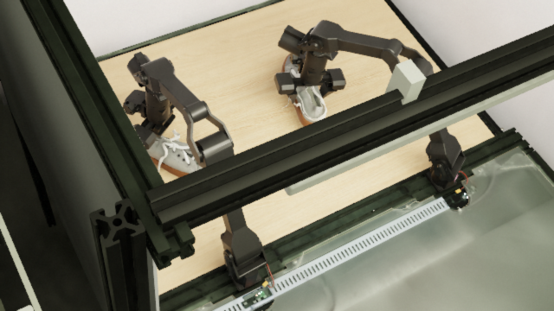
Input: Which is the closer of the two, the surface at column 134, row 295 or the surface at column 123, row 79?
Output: surface at column 134, row 295
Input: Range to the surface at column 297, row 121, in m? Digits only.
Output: 2.00
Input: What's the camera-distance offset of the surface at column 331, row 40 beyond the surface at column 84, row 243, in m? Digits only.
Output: 0.29
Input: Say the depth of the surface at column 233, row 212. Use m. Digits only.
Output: 1.57
